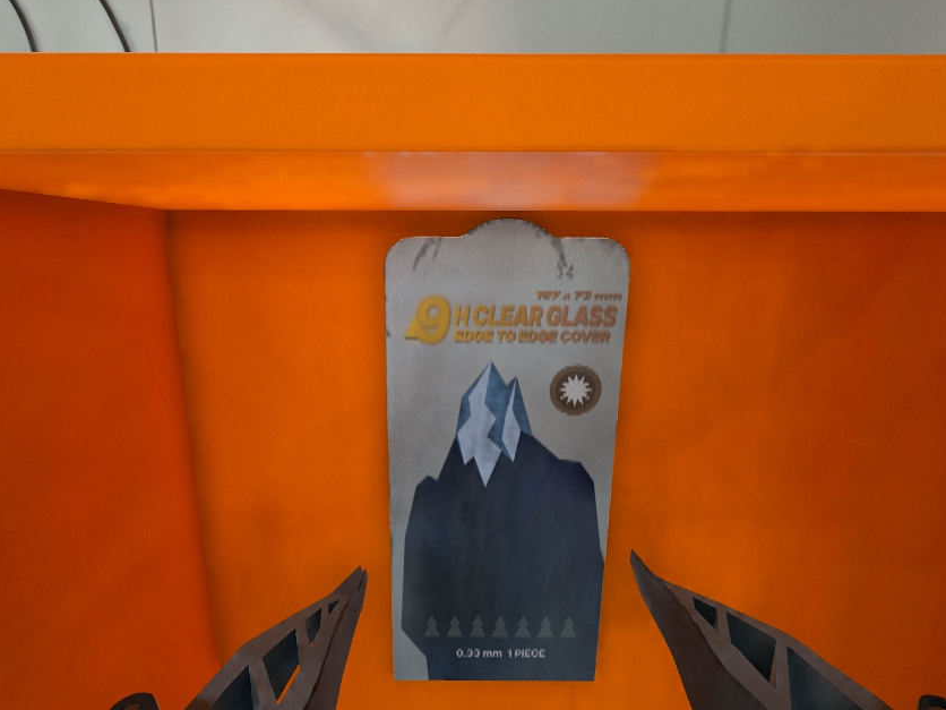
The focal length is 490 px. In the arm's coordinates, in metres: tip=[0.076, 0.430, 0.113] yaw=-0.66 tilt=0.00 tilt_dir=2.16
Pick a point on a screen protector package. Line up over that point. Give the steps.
Screen protector package: pixel (506, 528)
Spot straight below the gripper: (493, 522)
Error right in the image ≈ 0.004 m
Error up in the image ≈ -0.002 m
Image right, in the arm's axes = (cos(yaw), sin(yaw)) = (cos(-0.66), sin(-0.66)) = (0.790, -0.613)
Image up, in the arm's axes = (-sin(yaw), cos(yaw)) = (0.613, 0.790)
Move = error right × image right + error up × image up = 0.004 × (0.790, -0.613) + (-0.002) × (0.613, 0.790) = (0.002, -0.004) m
Target = tip + move = (0.076, 0.430) + (0.002, -0.004) = (0.078, 0.426) m
Distance to move = √(0.002² + (-0.004)²) = 0.004 m
Lined up before the move (within 0.02 m)? 0.004 < 0.02, so yes
